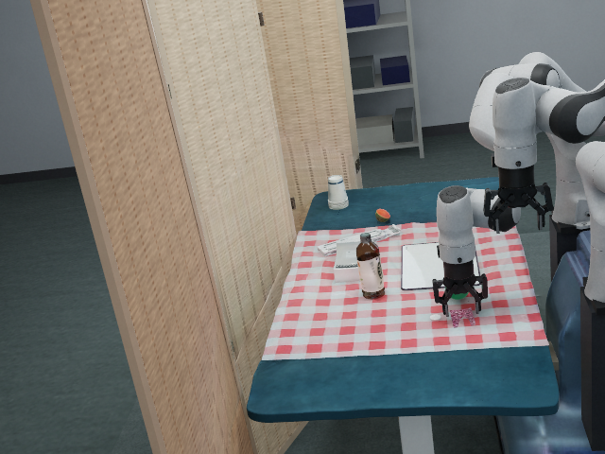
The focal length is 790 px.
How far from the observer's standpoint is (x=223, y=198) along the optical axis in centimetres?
234.0

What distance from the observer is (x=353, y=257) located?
2.385 metres

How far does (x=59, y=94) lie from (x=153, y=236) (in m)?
0.381

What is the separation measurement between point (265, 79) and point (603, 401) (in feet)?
4.462

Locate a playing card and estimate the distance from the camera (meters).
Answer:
(455, 315), 2.072 meters

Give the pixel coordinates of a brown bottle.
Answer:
[368, 284]

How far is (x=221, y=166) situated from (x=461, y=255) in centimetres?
77.8

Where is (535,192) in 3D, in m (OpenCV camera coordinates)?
(0.507, -0.075, 1.716)

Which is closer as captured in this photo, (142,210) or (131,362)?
(131,362)

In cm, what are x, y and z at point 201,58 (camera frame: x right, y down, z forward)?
(-28.2, -47.2, 220.7)

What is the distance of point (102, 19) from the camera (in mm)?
1295

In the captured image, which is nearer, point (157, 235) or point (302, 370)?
point (157, 235)

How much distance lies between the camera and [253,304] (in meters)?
2.523

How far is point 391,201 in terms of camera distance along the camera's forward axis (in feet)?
9.441

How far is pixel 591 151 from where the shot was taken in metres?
1.941

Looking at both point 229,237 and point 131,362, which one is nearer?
point 131,362

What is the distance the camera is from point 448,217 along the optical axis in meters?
1.902

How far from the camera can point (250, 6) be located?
2388mm

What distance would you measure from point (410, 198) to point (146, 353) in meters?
1.706
